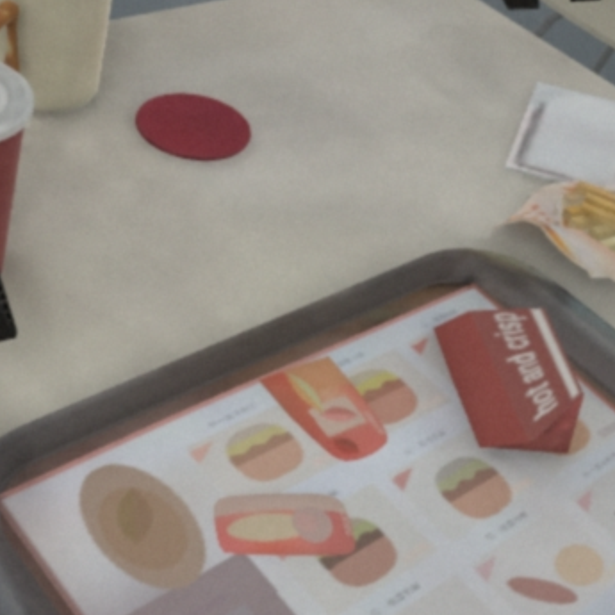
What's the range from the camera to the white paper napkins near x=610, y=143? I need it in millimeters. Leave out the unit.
930

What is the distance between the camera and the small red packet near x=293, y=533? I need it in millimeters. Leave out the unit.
540

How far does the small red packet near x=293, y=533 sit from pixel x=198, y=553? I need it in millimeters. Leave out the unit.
50

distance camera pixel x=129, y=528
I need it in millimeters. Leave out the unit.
528

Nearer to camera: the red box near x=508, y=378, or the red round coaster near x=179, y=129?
red box

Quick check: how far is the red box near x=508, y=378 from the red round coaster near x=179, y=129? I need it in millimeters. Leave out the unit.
341

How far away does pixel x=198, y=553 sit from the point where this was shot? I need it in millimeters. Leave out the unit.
525

